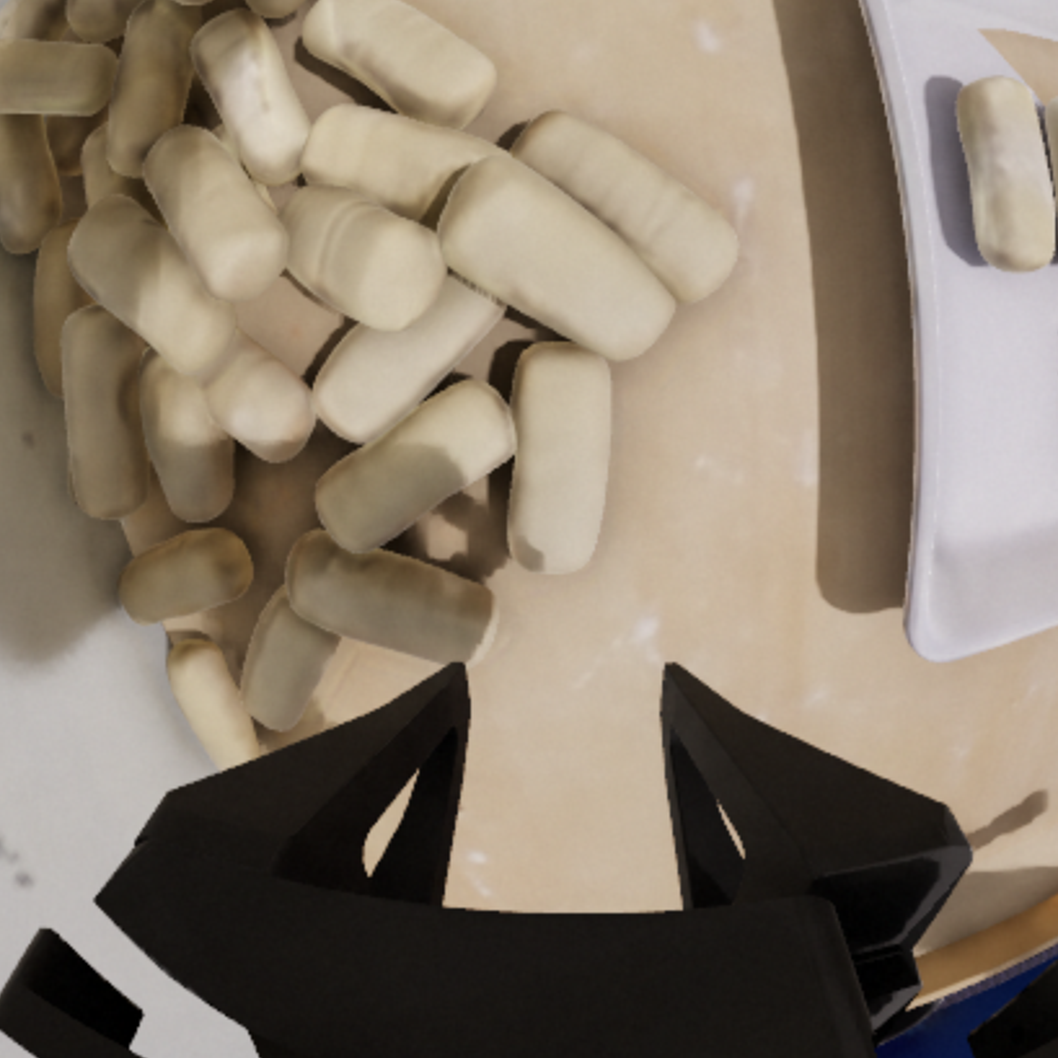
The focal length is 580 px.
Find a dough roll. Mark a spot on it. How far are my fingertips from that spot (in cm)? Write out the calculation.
Where the fingertips would meet: at (564, 688), depth: about 12.0 cm
Dough roll: at (575, 438), depth: about 15.0 cm
Ahead = object depth - fingertip depth = 15.0 - 12.0 = 3.0 cm
Right of the fingertips: about 0.2 cm
Down from the fingertips: about -5.6 cm
Total distance = sqrt(ahead^2 + right^2 + down^2) = sqrt(3.0^2 + 0.2^2 + (-5.6)^2) = 6.4 cm
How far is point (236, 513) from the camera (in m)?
0.182
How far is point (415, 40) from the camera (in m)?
0.115
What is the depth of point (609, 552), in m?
0.185
